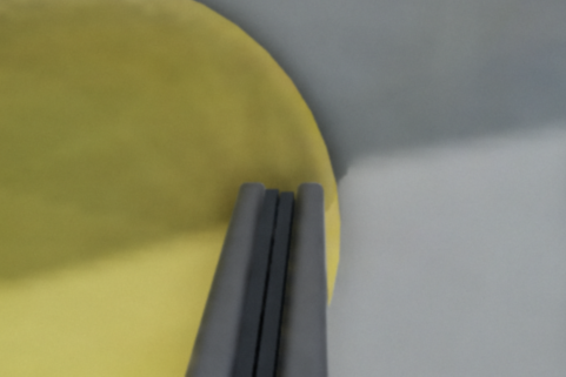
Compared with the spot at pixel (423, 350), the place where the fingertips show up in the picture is higher.
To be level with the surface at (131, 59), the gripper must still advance 3 centimetres.
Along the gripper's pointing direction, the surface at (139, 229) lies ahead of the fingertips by 1 centimetre.
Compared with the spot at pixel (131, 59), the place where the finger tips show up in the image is lower.
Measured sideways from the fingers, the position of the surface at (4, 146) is 5 centimetres to the left.
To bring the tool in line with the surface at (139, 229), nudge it left.
